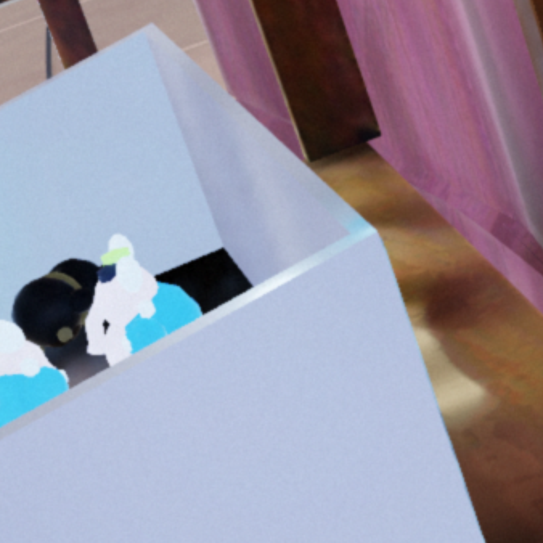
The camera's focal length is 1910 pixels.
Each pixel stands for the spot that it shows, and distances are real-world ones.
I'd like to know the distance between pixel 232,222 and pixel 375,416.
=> 213 mm
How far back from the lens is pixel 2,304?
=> 646 mm
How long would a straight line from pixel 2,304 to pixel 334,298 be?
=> 278 mm
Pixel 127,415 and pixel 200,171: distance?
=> 259 mm
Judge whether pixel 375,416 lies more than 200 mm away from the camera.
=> Yep
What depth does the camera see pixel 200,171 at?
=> 636 mm
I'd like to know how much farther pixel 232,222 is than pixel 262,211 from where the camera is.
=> 86 mm
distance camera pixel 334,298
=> 388 mm
